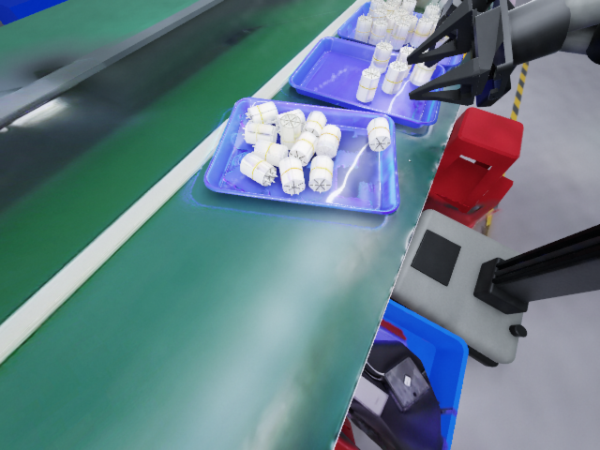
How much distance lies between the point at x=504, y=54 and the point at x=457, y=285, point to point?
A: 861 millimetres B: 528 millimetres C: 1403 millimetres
A
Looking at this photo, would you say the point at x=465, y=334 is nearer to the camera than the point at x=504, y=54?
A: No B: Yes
A
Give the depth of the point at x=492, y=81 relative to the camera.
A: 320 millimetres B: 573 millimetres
A
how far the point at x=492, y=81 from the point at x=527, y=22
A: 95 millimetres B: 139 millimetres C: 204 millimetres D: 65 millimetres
A
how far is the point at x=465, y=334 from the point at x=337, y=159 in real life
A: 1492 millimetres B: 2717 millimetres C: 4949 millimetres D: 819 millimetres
D
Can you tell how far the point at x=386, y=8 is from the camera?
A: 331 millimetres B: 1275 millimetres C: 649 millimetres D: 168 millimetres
C
